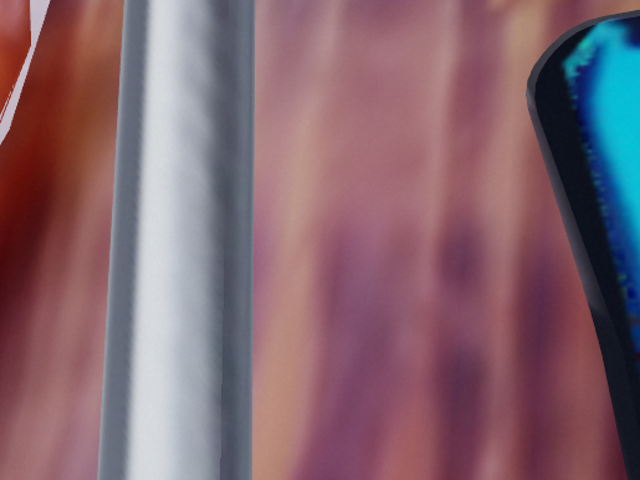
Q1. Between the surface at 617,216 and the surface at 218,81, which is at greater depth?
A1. The surface at 617,216

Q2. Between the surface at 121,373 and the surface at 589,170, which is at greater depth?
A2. The surface at 589,170

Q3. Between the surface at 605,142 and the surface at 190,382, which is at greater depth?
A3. The surface at 605,142

